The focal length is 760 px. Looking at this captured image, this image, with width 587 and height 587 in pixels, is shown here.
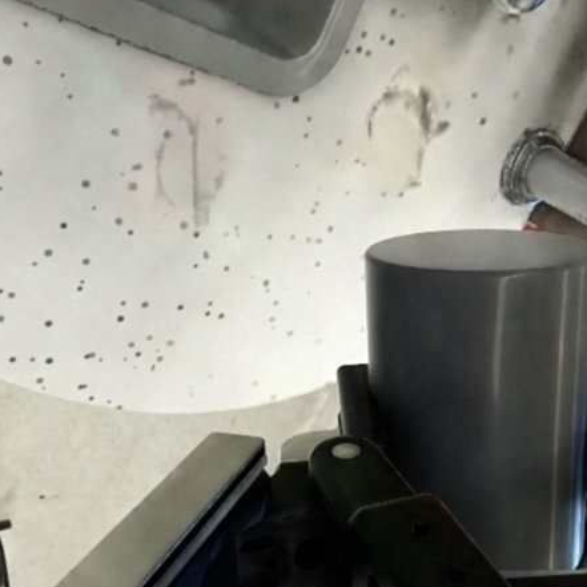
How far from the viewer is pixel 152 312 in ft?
1.161

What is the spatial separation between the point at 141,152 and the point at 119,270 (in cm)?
5.4

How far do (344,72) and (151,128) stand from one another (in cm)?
9.0

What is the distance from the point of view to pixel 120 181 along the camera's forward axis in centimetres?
31.5

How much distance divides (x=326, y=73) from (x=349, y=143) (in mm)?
39

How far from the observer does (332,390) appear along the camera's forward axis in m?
1.318

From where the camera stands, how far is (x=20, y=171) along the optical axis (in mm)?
293

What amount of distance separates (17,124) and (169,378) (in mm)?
145

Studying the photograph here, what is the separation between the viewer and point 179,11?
297mm

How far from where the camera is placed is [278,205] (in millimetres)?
359

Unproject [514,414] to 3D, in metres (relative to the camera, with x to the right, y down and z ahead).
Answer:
(0.038, 0.021, 0.129)

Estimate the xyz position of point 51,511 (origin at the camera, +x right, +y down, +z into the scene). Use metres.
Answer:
(-0.364, 0.330, 1.146)

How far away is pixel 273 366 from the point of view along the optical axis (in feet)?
1.342

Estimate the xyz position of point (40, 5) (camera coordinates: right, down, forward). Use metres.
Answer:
(-0.085, -0.097, 0.267)

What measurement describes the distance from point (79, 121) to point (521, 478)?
0.738 ft

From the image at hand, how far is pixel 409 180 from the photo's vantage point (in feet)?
1.282

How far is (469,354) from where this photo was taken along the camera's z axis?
0.127m
